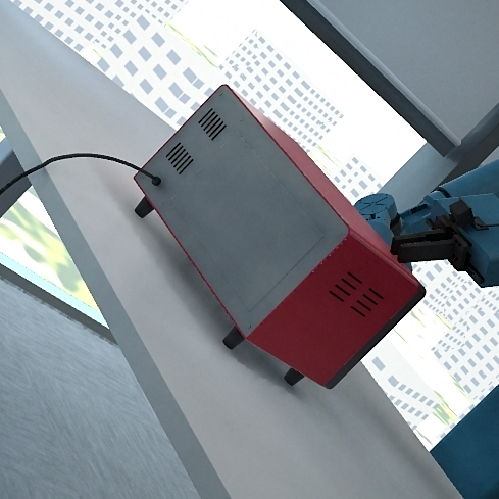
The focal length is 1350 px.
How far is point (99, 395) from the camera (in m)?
3.43
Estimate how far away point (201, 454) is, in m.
1.20
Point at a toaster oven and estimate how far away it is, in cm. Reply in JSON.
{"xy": [254, 181], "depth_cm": 161.9}
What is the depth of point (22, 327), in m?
3.39
